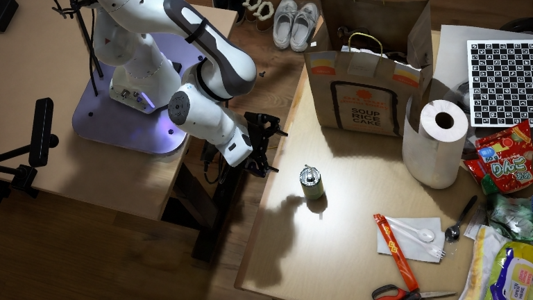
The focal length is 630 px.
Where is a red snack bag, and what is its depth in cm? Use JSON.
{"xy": [515, 172], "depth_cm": 162.6}
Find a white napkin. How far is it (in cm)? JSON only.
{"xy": [413, 246], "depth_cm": 164.2}
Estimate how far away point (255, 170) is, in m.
1.498
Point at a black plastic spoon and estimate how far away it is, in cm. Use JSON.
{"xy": [452, 234], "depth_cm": 163.9}
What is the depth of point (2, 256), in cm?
268.4
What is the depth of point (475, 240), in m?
1.620
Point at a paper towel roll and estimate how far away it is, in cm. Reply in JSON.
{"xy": [434, 170], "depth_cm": 160.1}
